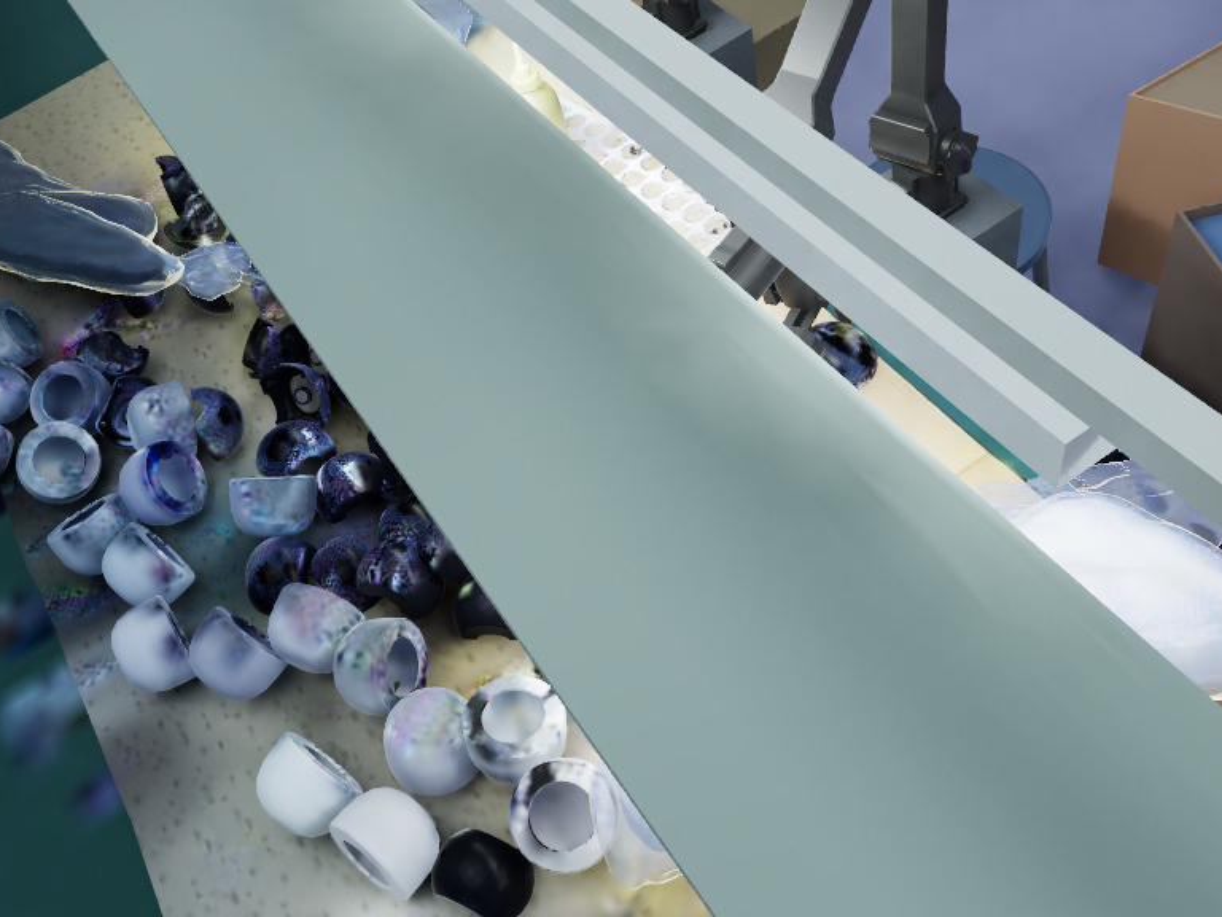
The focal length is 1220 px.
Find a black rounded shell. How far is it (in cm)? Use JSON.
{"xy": [467, 862], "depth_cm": 95.7}
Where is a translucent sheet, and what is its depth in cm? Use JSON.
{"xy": [77, 244], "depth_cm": 139.0}
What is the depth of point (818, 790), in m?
0.523
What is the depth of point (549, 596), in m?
0.611
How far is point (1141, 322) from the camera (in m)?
2.021
